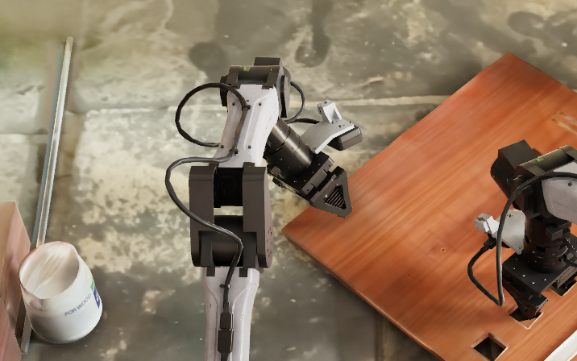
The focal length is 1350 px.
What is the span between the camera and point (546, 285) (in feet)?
5.600

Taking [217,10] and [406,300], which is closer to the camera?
[406,300]

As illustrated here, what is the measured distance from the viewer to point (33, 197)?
80.31 inches

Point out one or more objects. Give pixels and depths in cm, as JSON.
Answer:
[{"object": "thin metal rod", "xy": [43, 223], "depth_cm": 198.9}, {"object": "white glue pot", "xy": [62, 316], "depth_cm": 181.4}]

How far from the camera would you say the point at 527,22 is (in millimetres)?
2178

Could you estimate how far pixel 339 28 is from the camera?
2210mm

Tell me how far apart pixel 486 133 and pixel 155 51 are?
1.882 ft

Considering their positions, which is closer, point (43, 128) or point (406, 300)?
point (406, 300)

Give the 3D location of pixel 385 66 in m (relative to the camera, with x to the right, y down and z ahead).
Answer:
(0.155, -0.182, 2.145)

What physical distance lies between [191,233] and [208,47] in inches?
26.67

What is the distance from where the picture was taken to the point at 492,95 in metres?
2.050

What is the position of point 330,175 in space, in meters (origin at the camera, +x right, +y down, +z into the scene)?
(0.057, -0.007, 1.848)

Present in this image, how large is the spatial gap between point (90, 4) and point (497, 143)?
76.1cm

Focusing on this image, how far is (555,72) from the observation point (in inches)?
82.76

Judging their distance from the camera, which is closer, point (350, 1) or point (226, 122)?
point (226, 122)

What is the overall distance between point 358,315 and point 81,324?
37.9 cm

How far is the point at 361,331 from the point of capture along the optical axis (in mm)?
1830

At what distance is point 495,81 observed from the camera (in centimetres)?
206.8
